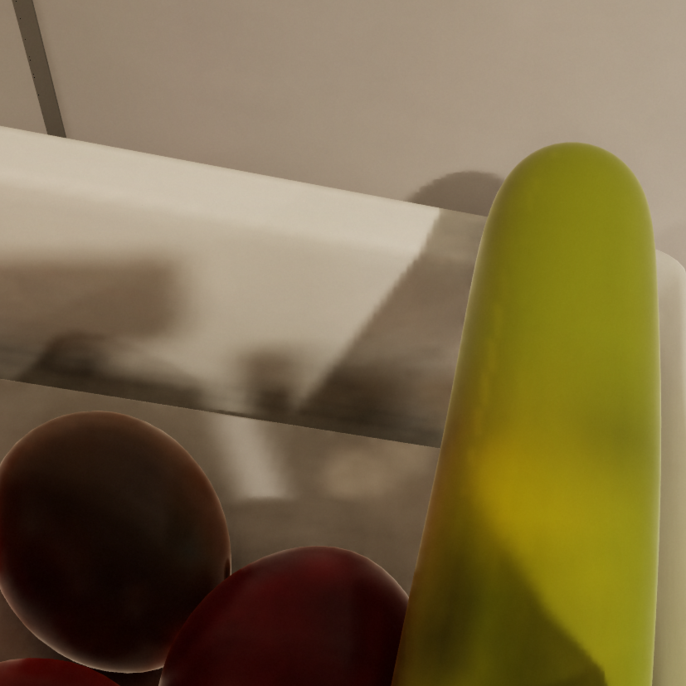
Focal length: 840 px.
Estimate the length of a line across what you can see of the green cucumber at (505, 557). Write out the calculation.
True size ≈ 6.1 cm
Edge pixels: (419, 551), (657, 569)
Size in the image = √((657 − 419)² + (569 − 551)²) = 239 px
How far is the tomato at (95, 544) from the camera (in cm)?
25.2
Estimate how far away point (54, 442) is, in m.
0.261
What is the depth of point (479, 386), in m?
0.229
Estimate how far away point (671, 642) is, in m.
0.232
